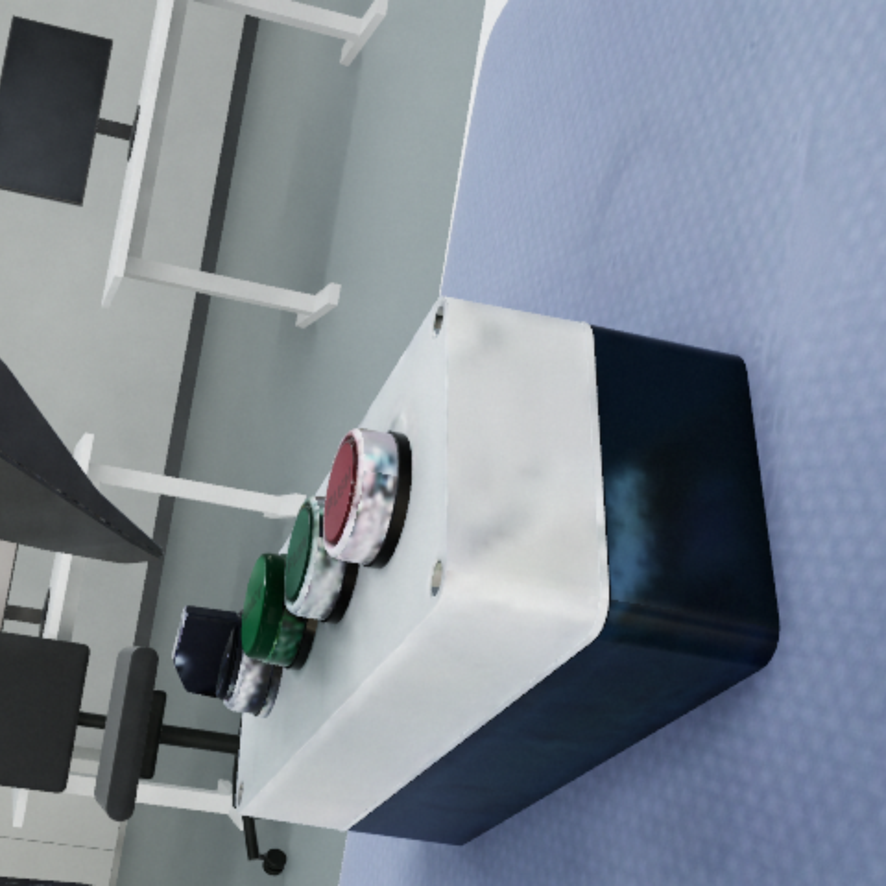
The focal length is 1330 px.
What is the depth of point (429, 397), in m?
0.27
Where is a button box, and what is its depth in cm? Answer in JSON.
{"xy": [565, 490], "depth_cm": 25.5}
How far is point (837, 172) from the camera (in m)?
0.26
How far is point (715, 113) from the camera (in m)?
0.32
